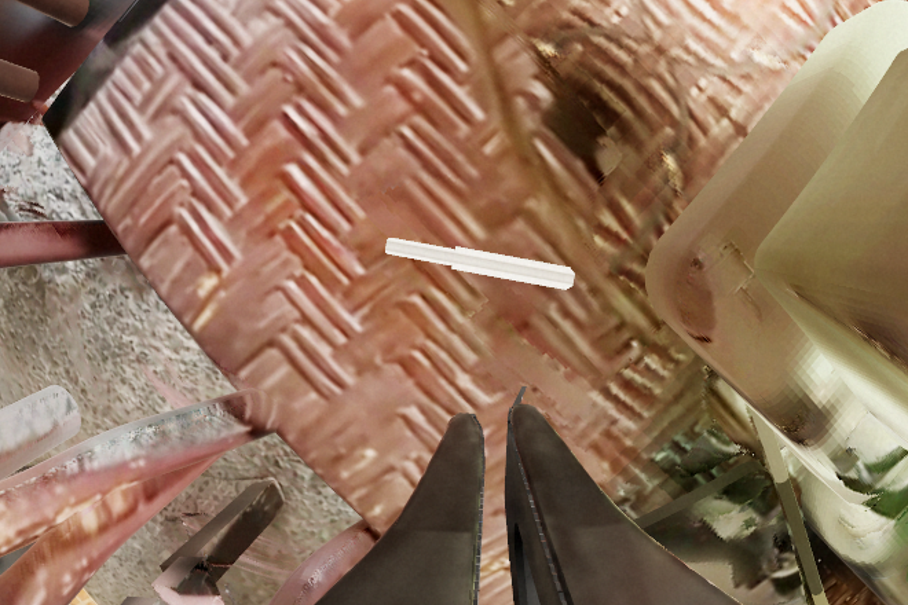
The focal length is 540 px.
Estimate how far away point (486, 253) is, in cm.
18.5
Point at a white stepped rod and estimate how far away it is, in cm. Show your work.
Position in the image: (458, 256)
Edges: (386, 245), (573, 279)
Apparent span = sqrt((573 - 386)^2 + (279 - 245)^2) = 190 px
Actual span ≈ 6.6 cm
Distance from the camera = focal length * actual span / apparent span = 540 * 6.6 / 190 = 18.8 cm
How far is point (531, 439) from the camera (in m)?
0.07
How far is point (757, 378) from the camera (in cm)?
14.6
